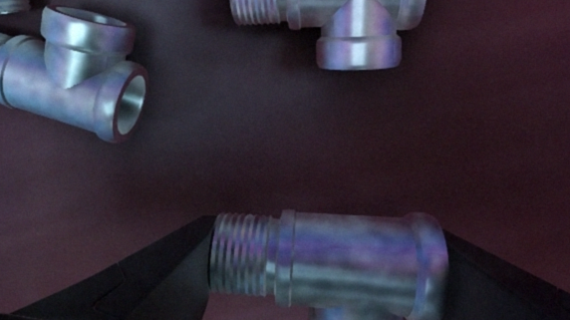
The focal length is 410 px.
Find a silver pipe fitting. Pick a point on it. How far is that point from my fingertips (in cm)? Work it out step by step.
Where the fingertips would meet: at (312, 240), depth ≈ 10.8 cm
Silver pipe fitting: at (384, 267), depth ≈ 8.9 cm
Forward = object depth − fingertip depth = 8.9 − 10.8 = -1.9 cm
Right of the fingertips ≈ 1.4 cm
Down from the fingertips ≈ 0.1 cm
Distance = √(forward² + right² + down²) = √((-1.9)² + 1.4² + 0.1²) = 2.4 cm
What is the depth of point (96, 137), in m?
0.144
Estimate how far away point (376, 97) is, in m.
0.140
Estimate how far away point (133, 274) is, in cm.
6.9
